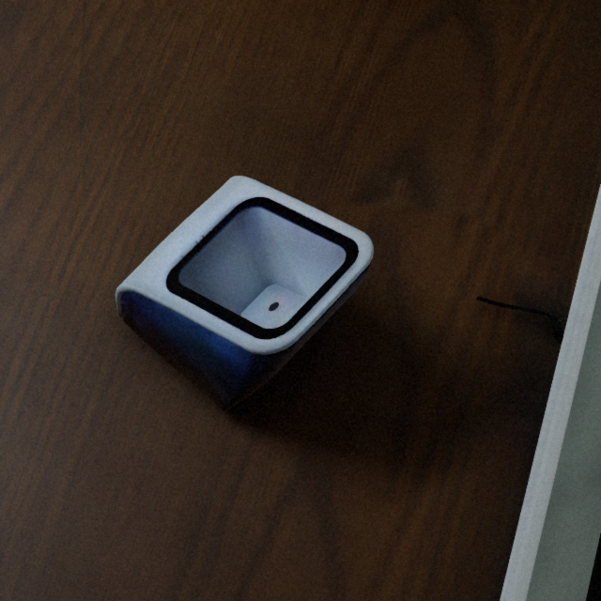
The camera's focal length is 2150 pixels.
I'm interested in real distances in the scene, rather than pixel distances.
straight-line distance pixel <4, 557> to pixel <462, 205> - 31.5 cm
pixel <285, 514> camera distance - 108.9 cm
depth reading for pixel <14, 411> - 111.5 cm
measured distance pixel <14, 411> to pixel <268, 560> - 15.5 cm
pixel <600, 41> camera depth - 123.2 cm
